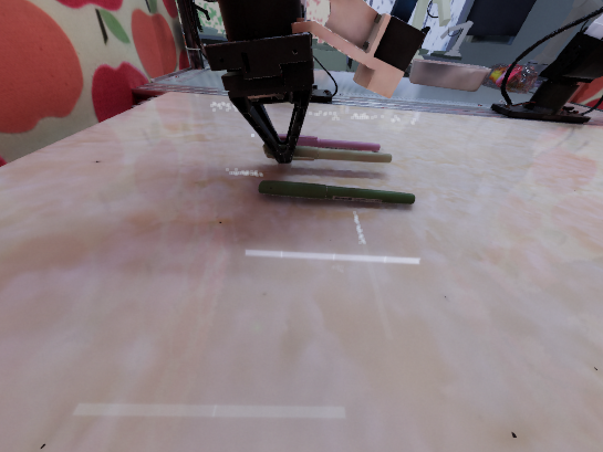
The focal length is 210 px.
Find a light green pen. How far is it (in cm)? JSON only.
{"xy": [352, 157], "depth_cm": 22.2}
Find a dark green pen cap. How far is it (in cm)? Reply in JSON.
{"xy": [300, 188], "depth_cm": 17.9}
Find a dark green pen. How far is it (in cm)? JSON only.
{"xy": [333, 193], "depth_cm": 18.1}
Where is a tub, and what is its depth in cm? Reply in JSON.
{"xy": [454, 76], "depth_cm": 69.6}
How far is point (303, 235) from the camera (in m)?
0.154
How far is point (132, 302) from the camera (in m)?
0.109
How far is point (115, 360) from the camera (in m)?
0.090
